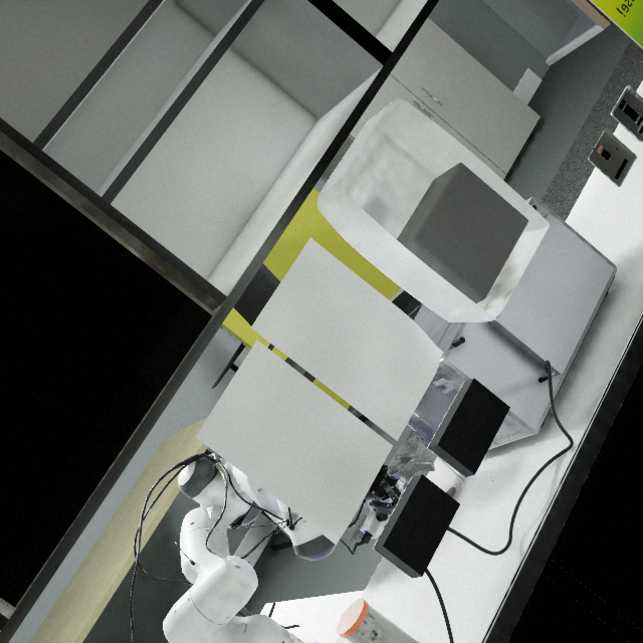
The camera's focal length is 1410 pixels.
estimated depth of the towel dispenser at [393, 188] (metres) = 2.64
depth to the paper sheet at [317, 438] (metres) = 2.28
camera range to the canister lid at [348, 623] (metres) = 2.48
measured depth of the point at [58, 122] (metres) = 2.22
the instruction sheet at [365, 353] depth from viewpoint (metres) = 2.36
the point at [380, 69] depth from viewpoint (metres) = 2.53
